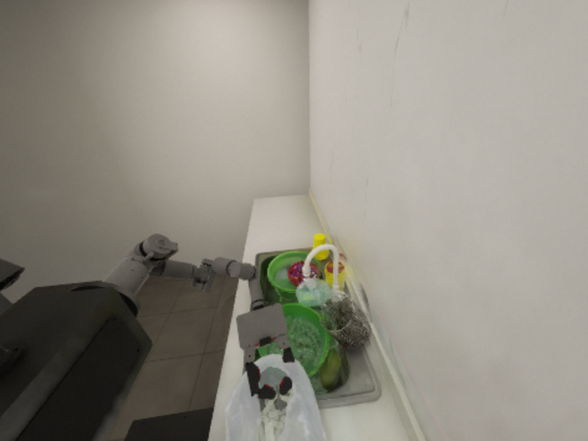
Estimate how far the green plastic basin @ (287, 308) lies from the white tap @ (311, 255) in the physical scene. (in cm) The distance from the white tap @ (311, 255) to the green plastic basin @ (287, 308) is 34.7 centimetres.
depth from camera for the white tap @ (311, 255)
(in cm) The range from the camera to the white tap @ (311, 255) is 81.3 centimetres.
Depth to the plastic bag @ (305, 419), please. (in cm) From where the picture was taken, the plastic bag @ (305, 419) is about 57.2 centimetres away.
